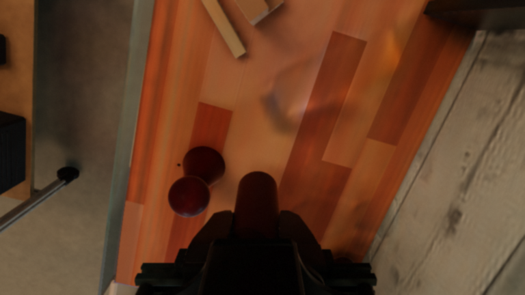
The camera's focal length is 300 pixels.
Input: Is the gripper lined up with the dark red toy to within 0.033m?
Output: no
Input: How far do you have to raise or lower the gripper, in its own frame, to point straight at the wooden stick?
Output: Go 0.113m up.
Input: How far ahead of the fingertips is the wooden stick, measured along the gripper's pointing direction?
Output: Around 0.098m to go.
